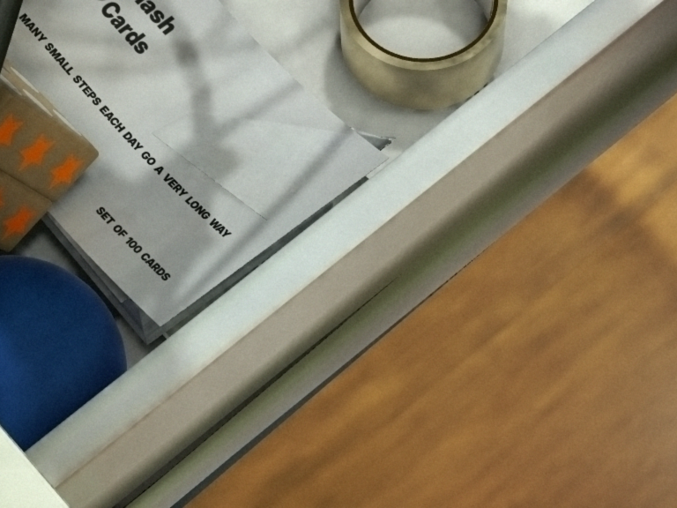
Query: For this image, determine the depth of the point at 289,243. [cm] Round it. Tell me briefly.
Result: 64 centimeters from the camera.
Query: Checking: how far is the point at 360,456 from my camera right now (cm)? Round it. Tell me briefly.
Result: The depth is 121 centimeters.
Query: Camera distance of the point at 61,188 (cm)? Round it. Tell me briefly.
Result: 67 centimeters from the camera.
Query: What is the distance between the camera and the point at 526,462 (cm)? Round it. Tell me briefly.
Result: I'd say 121 centimeters.
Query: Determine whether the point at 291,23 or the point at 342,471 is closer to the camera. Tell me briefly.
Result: The point at 291,23, by the look of it.
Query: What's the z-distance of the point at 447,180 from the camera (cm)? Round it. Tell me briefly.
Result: Approximately 65 centimeters.
